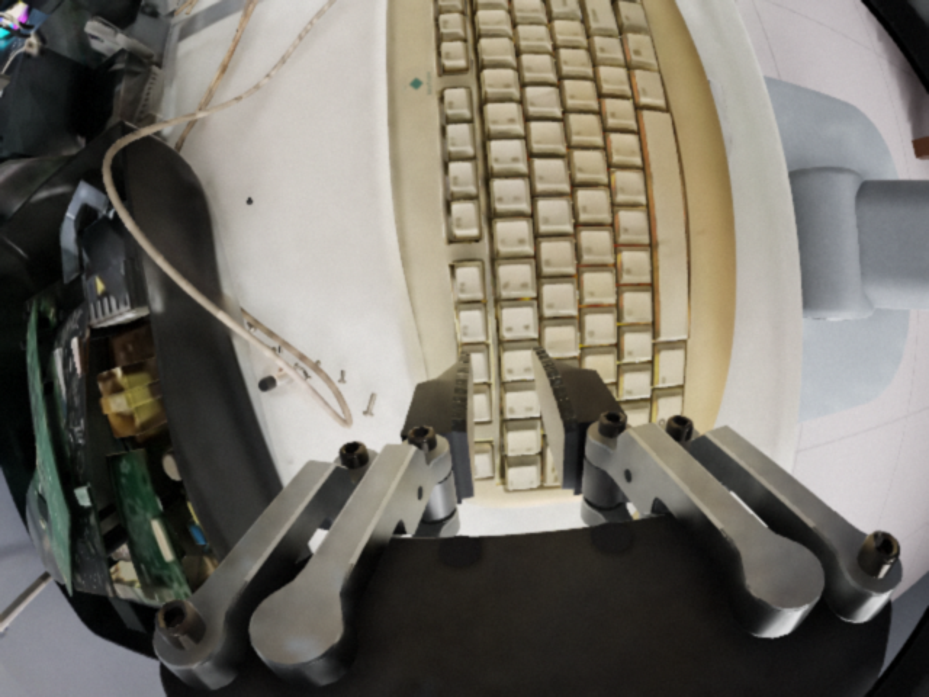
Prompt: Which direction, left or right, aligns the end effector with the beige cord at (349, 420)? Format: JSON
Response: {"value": "left"}

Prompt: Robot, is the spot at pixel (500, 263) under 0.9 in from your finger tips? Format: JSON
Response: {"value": false}

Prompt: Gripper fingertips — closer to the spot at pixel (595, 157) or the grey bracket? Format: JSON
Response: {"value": "spot at pixel (595, 157)"}

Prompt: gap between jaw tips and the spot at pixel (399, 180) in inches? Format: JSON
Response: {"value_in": 3.9}

